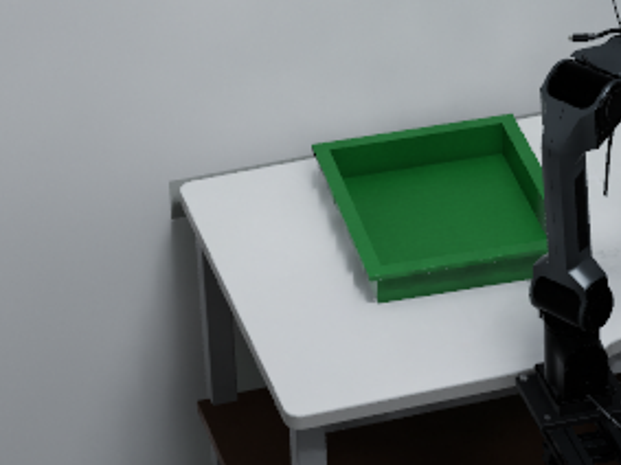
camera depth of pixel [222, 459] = 4.7 m
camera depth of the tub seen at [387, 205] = 4.5 m
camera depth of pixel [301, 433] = 4.2 m
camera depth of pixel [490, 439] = 4.7 m
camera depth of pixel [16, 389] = 4.8 m
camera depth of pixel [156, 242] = 4.7 m
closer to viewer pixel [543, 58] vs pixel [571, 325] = pixel [571, 325]
